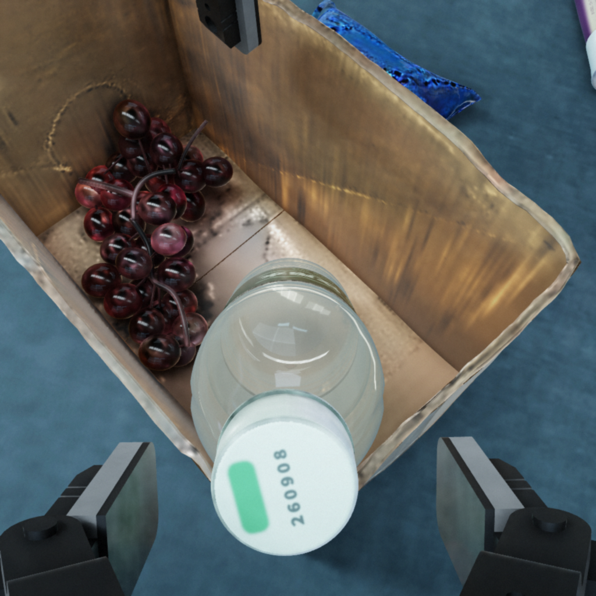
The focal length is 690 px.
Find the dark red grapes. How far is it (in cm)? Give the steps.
Pixel: (169, 194)
Edges: (129, 334), (163, 120)
Span in the image = √((163 - 129)² + (334 - 120)²) = 217 px
True span ≈ 12.1 cm
Distance from the camera = focal length × true span / span in the image = 690 × 12.1 / 217 = 38.5 cm
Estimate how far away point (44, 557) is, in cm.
9.8
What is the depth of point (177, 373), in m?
0.366
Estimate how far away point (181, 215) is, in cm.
36.9
